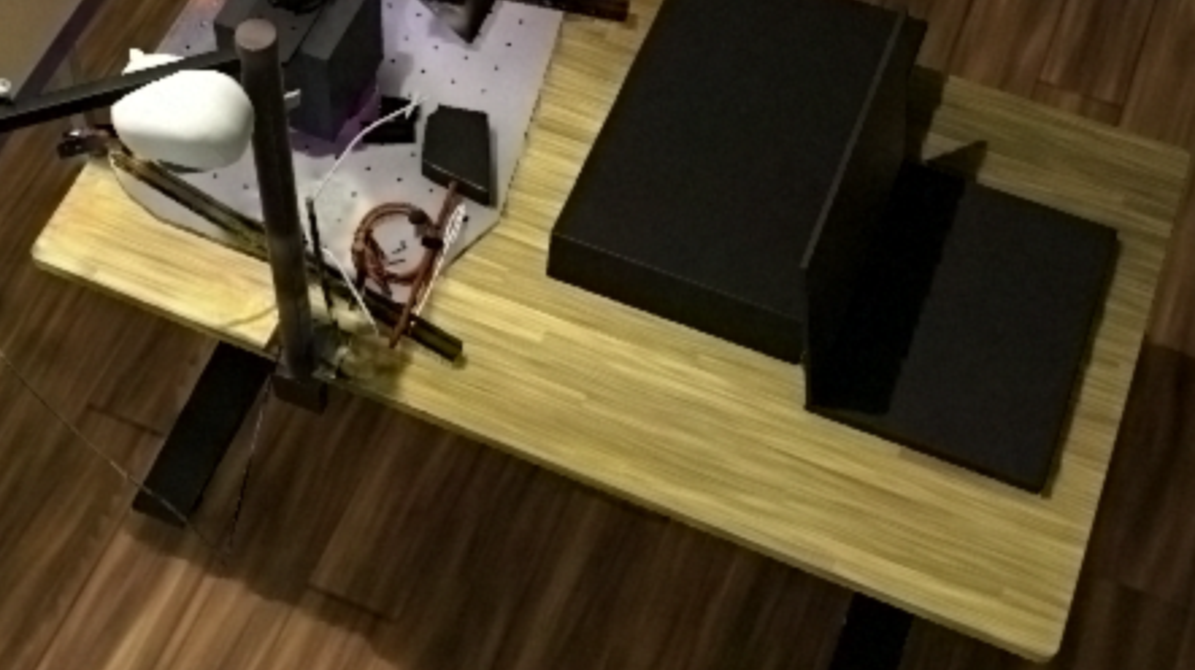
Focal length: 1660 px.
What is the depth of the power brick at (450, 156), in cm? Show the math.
Actual size ≈ 7.6 cm
Edge pixels: (422, 156), (488, 156)
Size in the image = 488 - 422 = 66 px
Depth = focal length · actual size / size in the image = 1660 · 7.6 / 66 = 191.2 cm
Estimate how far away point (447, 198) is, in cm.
189.5
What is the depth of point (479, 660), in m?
2.44
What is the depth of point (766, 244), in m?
1.80
